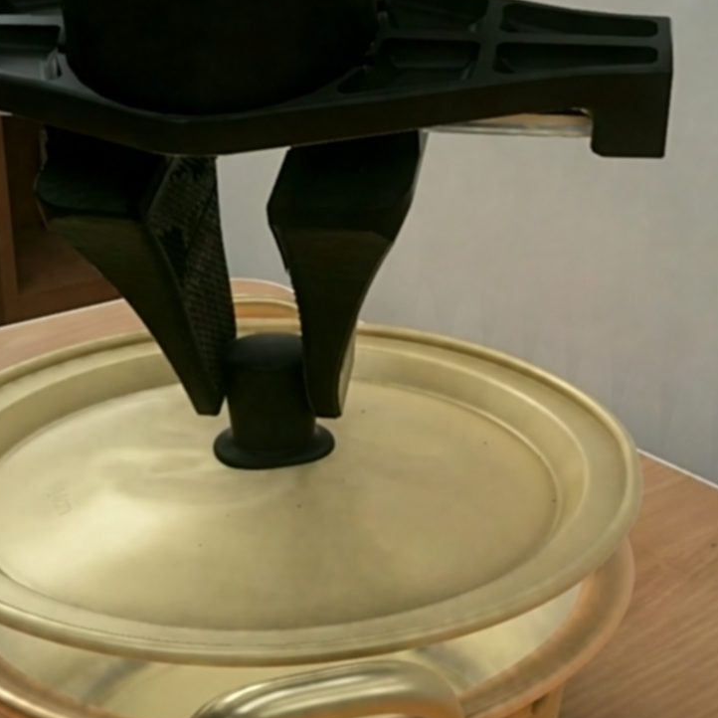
Query: What is the depth value of the point at (574, 346)? (in centimetres) Answer in a sentence.
Result: Along the camera's viewing axis, the point at (574, 346) is 55.6 cm out.
Query: Check whether the distance from the camera to the point at (153, 468) is below 10 cm. True or false?
Result: False
Query: the point at (381, 282) or the point at (359, 179) nearer to camera
Answer in a sentence.
Result: Of the point at (381, 282) and the point at (359, 179), the camera is closer to the point at (359, 179).
